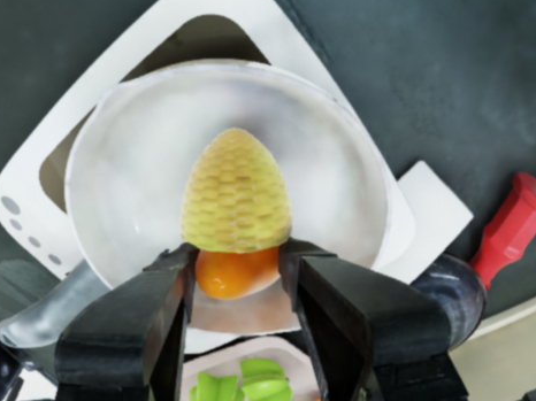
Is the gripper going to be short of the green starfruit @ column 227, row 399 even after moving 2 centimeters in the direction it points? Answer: yep
